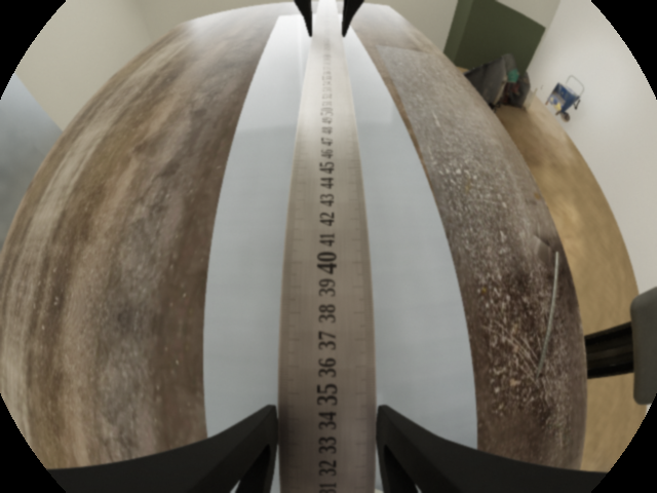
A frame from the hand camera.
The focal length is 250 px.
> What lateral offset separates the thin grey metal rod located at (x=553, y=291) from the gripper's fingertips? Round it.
Right by 21 cm
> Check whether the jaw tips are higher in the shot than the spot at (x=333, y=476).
Yes
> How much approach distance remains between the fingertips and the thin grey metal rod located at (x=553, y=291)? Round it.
9 cm
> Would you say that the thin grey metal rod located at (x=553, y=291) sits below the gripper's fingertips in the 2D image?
No
